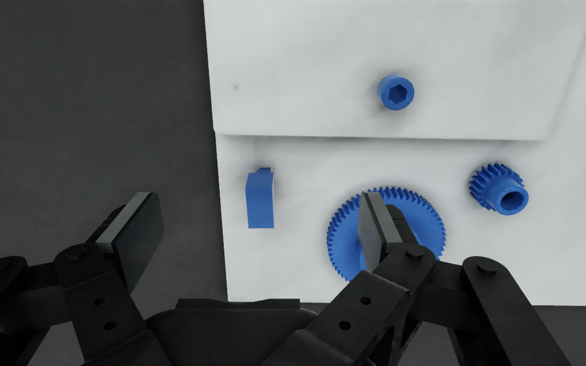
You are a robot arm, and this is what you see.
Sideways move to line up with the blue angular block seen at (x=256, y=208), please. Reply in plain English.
From here, 0.3 centimetres left.
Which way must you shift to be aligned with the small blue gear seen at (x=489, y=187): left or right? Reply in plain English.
Pretty sure it's right.
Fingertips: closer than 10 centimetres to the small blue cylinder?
Yes
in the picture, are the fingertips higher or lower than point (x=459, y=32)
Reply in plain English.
In the picture, the fingertips appear lower than point (x=459, y=32).
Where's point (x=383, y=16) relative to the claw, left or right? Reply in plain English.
Confirmed: right.
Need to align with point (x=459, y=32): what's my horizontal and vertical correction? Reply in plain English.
Roughly 8.0 centimetres right and 6.8 centimetres up.
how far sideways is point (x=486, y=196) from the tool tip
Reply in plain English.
For point (x=486, y=196): 10.9 centimetres right.
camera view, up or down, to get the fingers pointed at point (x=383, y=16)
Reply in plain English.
Go up.
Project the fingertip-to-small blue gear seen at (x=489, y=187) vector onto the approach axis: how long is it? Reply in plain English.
Approx. 2.1 centimetres.
